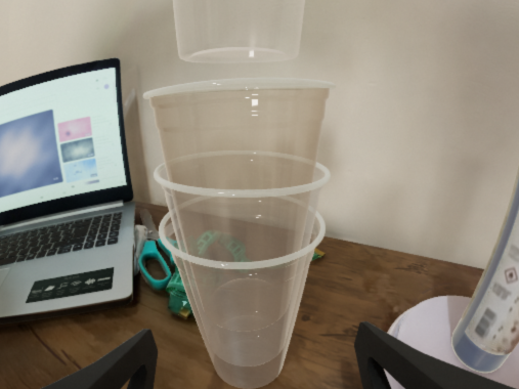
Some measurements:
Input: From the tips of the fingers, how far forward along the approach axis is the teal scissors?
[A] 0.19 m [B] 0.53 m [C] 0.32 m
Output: [A] 0.19 m
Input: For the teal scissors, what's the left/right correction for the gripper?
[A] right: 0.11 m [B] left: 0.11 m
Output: [B] left: 0.11 m
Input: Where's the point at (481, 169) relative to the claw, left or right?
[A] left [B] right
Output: [B] right
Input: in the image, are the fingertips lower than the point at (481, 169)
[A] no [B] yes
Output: [B] yes
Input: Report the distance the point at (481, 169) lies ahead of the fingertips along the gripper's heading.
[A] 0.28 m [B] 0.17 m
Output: [B] 0.17 m
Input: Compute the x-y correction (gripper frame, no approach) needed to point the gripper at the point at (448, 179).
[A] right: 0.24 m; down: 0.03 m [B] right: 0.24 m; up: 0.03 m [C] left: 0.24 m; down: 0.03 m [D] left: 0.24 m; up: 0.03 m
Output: [B] right: 0.24 m; up: 0.03 m
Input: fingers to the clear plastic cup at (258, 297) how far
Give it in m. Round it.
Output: 0.02 m
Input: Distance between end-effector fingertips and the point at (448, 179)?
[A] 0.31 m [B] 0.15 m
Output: [A] 0.31 m
